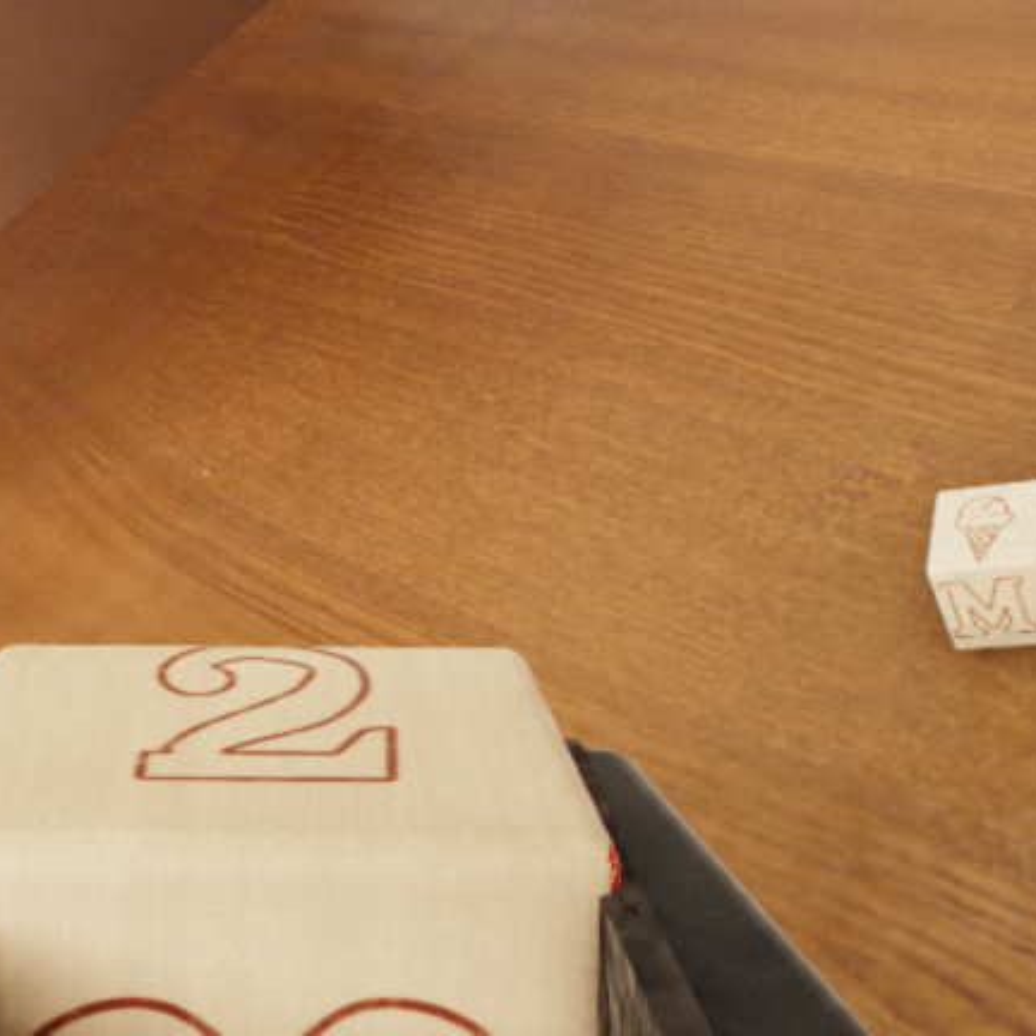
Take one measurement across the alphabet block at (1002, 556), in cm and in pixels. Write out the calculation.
Real span: about 4.1 cm
Edge pixels: (998, 484), (1009, 645)
Span in pixels = sqrt((1009 - 998)^2 + (645 - 484)^2) = 161 px
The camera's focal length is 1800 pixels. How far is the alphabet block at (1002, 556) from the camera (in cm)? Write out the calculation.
Depth = focal length * real span / span in pixels = 1800 * 4.1 / 161 = 45.8 cm
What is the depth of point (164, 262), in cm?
86.8
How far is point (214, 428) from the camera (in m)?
0.729
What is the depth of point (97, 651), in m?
0.099
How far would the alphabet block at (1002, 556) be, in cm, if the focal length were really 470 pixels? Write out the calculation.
Depth = focal length * real span / span in pixels = 470 * 4.1 / 161 = 12.0 cm
